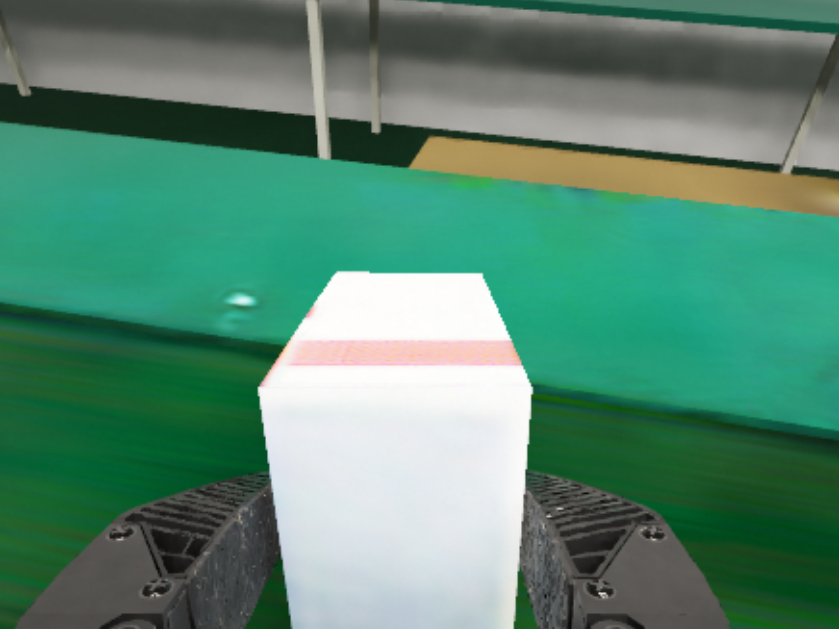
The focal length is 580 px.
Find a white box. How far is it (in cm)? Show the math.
Pixel: (381, 374)
Edge pixels: (277, 528), (521, 528)
Apparent span = 521 - 277 = 244 px
Physical span ≈ 6.0 cm
Depth = focal length · physical span / apparent span = 580 · 6.0 / 244 = 14.3 cm
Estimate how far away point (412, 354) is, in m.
0.149
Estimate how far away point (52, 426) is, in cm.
35.4
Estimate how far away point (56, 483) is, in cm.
32.0
